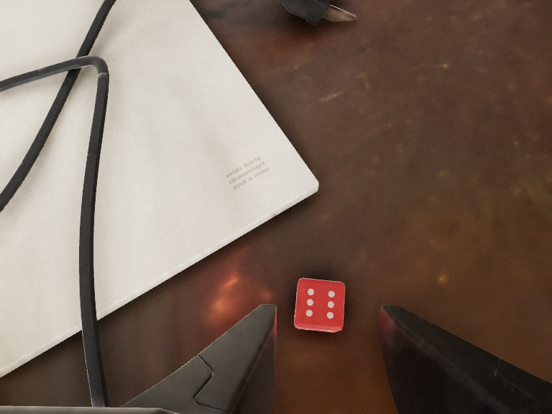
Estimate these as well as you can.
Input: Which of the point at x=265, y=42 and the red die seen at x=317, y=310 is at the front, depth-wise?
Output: the red die seen at x=317, y=310
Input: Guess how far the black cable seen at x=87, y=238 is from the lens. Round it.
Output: 11 cm
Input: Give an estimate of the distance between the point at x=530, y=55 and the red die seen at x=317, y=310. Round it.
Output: 13 cm
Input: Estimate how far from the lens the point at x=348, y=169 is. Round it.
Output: 15 cm
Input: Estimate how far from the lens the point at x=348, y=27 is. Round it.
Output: 17 cm
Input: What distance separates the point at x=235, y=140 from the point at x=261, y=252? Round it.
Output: 4 cm
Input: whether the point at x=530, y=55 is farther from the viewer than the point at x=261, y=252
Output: yes
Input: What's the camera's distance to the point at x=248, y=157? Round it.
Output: 14 cm
